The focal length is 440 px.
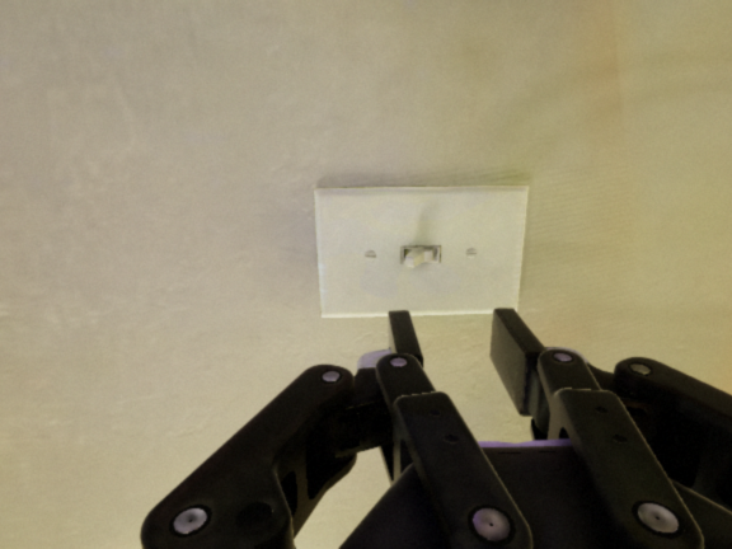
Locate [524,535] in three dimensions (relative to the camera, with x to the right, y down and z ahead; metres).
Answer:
(0.023, 0.038, 0.063)

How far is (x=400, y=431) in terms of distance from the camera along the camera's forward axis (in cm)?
9.2

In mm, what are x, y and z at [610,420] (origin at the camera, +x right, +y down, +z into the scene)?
(49, 30, 86)

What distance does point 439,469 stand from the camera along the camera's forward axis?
75 millimetres

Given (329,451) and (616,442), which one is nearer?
(616,442)

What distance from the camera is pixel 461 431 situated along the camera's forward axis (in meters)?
0.084

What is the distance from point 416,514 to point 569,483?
1.17 inches

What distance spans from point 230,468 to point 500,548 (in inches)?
1.94

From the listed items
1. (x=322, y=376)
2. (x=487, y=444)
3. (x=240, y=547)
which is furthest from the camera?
(x=322, y=376)

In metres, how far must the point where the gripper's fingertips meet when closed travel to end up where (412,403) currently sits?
0.077

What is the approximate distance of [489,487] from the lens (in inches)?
2.76

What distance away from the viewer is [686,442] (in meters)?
0.108

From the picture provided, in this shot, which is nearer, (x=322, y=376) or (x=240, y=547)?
(x=240, y=547)

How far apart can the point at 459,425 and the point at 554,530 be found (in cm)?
2.3

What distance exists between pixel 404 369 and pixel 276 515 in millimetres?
51

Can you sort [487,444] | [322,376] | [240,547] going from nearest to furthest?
[240,547] → [487,444] → [322,376]

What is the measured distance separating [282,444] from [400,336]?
0.059m

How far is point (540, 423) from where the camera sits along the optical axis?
0.123 meters

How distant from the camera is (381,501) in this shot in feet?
0.259

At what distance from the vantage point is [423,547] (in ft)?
0.225

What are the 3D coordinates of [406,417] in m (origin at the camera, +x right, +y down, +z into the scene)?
(0.008, 0.030, 0.089)

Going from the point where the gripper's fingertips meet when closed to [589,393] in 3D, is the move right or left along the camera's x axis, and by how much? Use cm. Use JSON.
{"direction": "right", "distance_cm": 1.7}

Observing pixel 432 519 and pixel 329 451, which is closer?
pixel 432 519

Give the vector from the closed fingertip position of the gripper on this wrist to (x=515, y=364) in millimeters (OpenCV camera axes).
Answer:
(15, 6, -30)

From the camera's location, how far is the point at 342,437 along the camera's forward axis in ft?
0.366
